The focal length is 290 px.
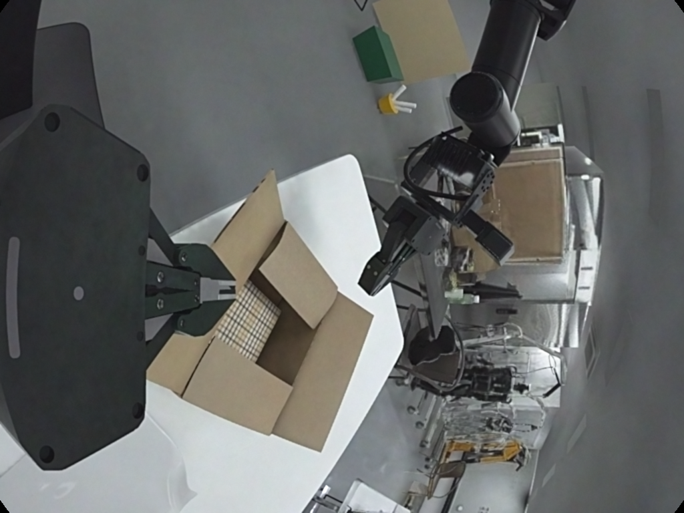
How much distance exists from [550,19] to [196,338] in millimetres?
589

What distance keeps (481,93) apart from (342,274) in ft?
1.389

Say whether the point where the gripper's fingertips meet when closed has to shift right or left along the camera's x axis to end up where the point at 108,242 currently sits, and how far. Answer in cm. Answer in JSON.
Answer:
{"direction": "right", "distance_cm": 1.8}

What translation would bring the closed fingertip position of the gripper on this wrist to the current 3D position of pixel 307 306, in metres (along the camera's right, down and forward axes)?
(0.033, 0.043, 0.195)

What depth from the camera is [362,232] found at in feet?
2.181

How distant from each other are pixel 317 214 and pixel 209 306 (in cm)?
41.5

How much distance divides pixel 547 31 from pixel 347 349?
56.7 centimetres

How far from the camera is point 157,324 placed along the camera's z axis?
96 millimetres

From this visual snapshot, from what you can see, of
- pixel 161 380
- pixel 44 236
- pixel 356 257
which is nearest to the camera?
pixel 44 236

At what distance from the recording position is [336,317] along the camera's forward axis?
389 mm

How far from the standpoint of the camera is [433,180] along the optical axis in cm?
134.9

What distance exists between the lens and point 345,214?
609 mm

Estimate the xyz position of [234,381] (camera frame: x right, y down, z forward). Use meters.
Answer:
(-0.107, 0.125, 0.256)

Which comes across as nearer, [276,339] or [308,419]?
[308,419]

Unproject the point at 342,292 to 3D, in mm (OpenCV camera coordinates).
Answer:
(1, 74, 593)

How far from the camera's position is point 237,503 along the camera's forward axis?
33.0 cm

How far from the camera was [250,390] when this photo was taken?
27.1cm

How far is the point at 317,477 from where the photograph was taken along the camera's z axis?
500 millimetres

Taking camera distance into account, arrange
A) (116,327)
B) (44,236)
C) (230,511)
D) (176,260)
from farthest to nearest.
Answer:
(230,511) → (176,260) → (116,327) → (44,236)

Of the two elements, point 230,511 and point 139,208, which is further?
point 230,511

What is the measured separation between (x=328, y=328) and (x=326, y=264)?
0.194 meters

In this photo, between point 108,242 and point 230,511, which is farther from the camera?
point 230,511

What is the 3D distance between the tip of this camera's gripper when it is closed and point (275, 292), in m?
0.280

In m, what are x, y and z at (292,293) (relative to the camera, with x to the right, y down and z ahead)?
(-0.057, 0.043, 0.329)

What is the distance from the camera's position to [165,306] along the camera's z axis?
0.314 feet

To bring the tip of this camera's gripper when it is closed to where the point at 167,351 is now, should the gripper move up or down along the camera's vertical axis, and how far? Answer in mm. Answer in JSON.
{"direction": "down", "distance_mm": 52}

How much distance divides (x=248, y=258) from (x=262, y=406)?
0.535 ft
